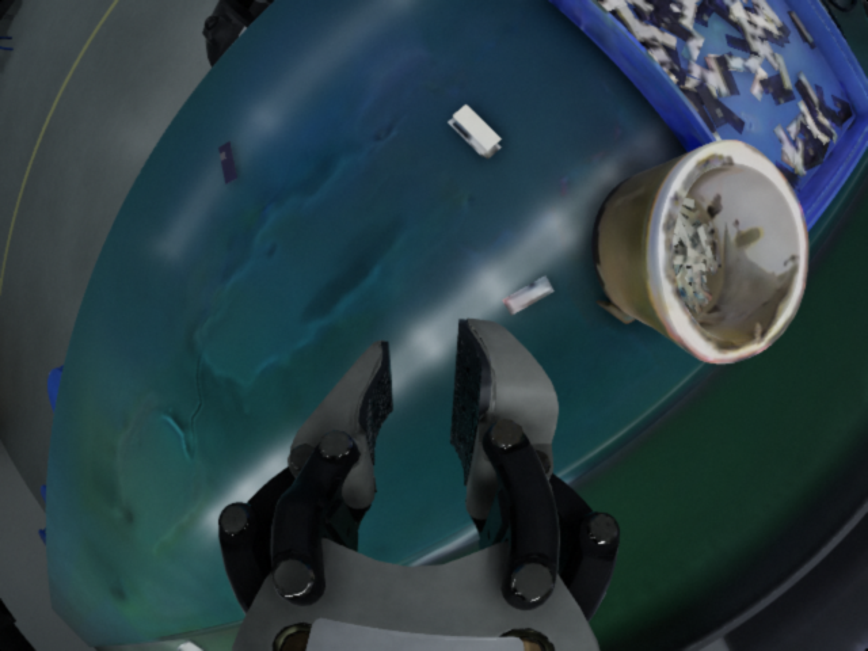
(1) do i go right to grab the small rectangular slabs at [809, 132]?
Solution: Yes.
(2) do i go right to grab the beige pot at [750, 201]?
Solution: Yes.
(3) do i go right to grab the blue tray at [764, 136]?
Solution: Yes.
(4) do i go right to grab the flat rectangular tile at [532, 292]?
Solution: Yes.
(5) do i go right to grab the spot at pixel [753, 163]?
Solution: Yes.
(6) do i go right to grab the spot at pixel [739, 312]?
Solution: Yes.
